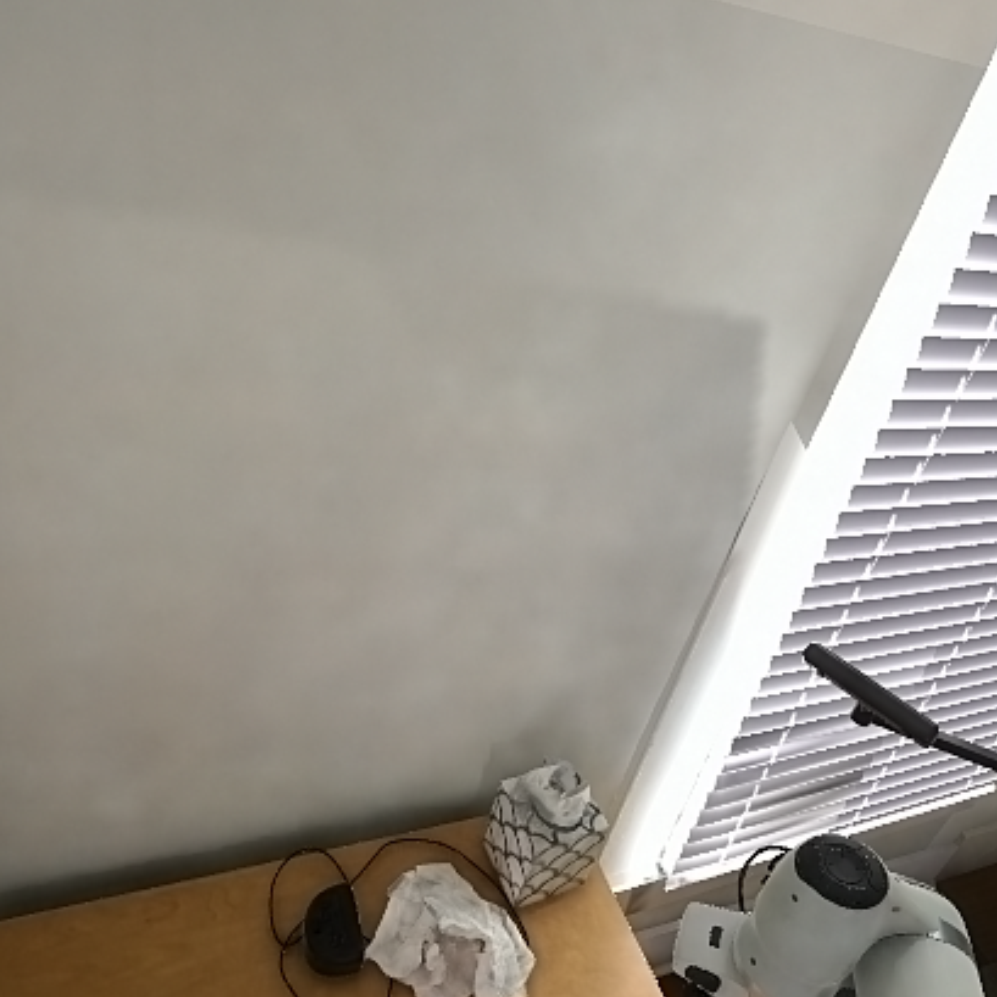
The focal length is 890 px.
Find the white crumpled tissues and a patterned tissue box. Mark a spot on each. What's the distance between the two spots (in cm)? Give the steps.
White crumpled tissues: pixel (452, 912), depth ~ 109.5 cm
Patterned tissue box: pixel (544, 856), depth ~ 114.8 cm
Offset across the image ~ 12.3 cm
Depth offset = 114.8 - 109.5 = 5.3 cm
Straight-line distance = sqrt(offset across the image**2 + depth offset**2) = sqrt(12.3**2 + 5.3**2) = 13.4 cm
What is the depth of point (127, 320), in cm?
75.6
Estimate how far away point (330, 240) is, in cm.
78.0
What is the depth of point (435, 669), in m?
1.15
